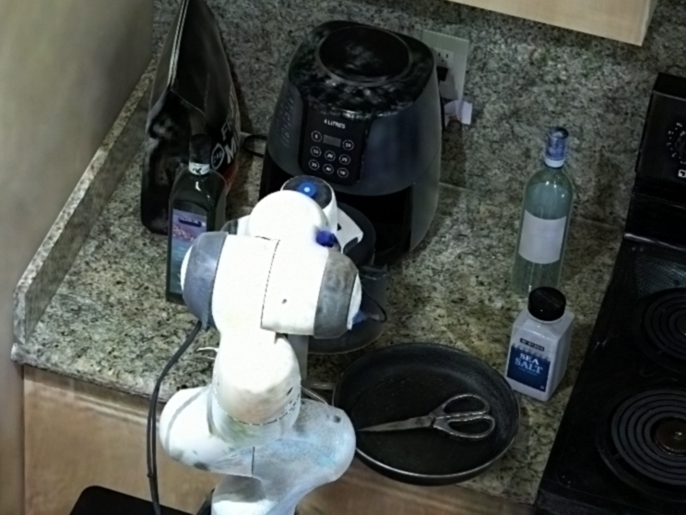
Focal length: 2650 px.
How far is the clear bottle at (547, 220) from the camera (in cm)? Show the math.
Real size ≈ 7.4 cm
Edges: (520, 216), (568, 224)
Apparent size = √((568 - 520)² + (224 - 216)²) = 49 px
Distance = focal length × real size / apparent size = 2650 × 7.4 / 49 = 400.2 cm
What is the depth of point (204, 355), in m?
3.87
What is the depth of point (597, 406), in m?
3.87
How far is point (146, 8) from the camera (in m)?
4.25
